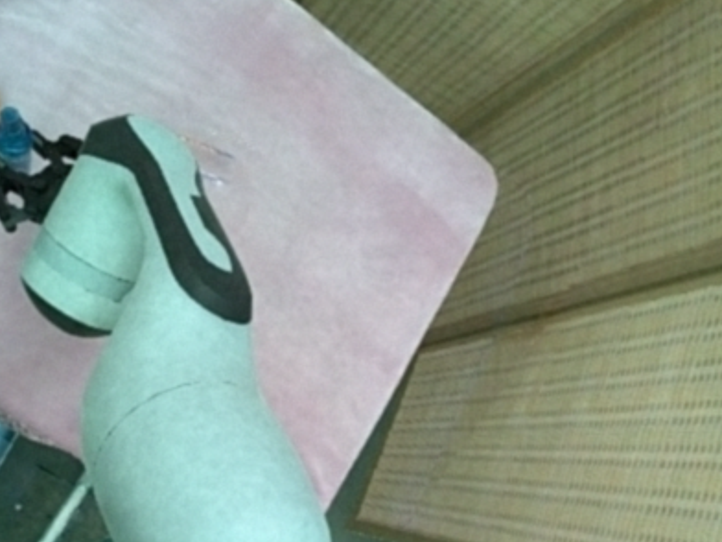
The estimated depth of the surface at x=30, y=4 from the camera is 92.3 cm.
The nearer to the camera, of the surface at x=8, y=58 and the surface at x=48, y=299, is the surface at x=48, y=299.
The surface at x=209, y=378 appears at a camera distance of 37.3 cm.
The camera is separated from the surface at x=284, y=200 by 102.3 cm.
